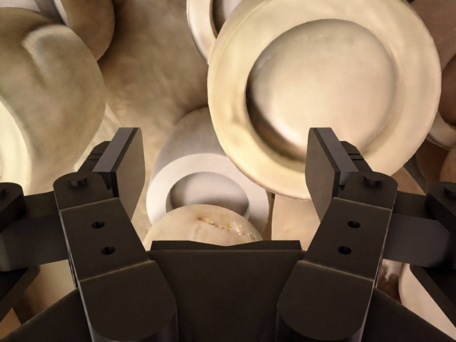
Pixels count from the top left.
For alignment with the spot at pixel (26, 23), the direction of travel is left.
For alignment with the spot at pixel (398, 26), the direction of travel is right.
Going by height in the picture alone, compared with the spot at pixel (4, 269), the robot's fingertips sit higher.
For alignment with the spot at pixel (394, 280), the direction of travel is right.
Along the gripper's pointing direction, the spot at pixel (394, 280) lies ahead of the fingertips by 103 millimetres.
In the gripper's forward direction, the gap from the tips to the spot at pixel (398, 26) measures 88 millimetres.
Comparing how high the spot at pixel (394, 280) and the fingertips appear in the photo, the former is lower.
